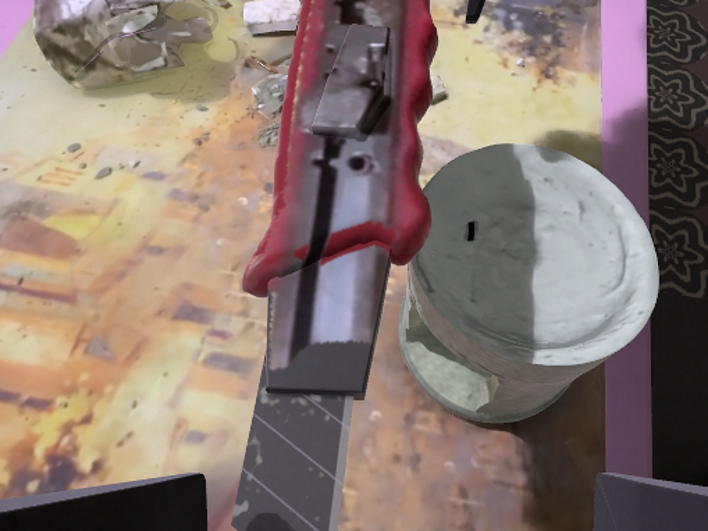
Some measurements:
1. As seen in the photo, which lies farther from the camera: the pale green cylindrical container @ x=536, y=307 or the red utility knife @ x=324, y=349?
The pale green cylindrical container.
2. As seen in the photo, which lies farther from the camera: point x=192, y=24 or point x=287, y=357?
Point x=192, y=24.
3. As seen in the photo, which lies farther from the camera: point x=320, y=24 or the small off-white block @ x=274, y=20?
The small off-white block @ x=274, y=20.
4. As seen in the photo, which lies farther from the camera: point x=598, y=237 or point x=669, y=521?
Point x=598, y=237.
5. As seen in the photo, which lies farther from the camera: point x=575, y=346 or point x=333, y=523?
Point x=575, y=346.
